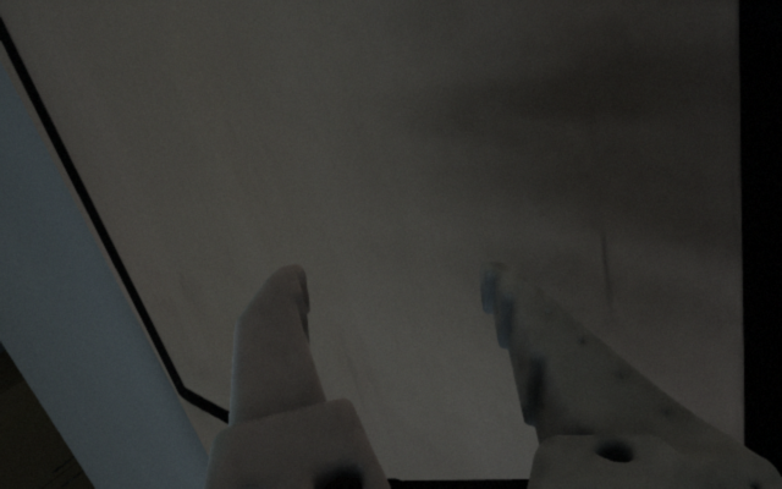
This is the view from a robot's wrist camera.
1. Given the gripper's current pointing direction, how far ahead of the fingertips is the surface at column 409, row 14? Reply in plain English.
In the gripper's forward direction, the gap from the tips to the surface at column 409, row 14 measures 0.071 metres.
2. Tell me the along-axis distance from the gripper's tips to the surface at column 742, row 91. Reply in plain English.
To be level with the surface at column 742, row 91, the gripper must still advance 0.016 metres.
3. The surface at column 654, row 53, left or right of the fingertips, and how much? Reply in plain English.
Laterally, the surface at column 654, row 53 lies away from the gripper tips by 0.057 metres right.
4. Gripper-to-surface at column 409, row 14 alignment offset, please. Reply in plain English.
Centering the claw on the surface at column 409, row 14 means moving it 0.001 metres right and 0.043 metres up.
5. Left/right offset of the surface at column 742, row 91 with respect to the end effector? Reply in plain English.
The arm's lateral step to align the jaws with the surface at column 742, row 91 is 0.073 metres right.
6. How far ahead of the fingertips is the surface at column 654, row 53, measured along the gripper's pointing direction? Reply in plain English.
The remaining forward travel before the fingers are even with the surface at column 654, row 53 is 0.028 metres.
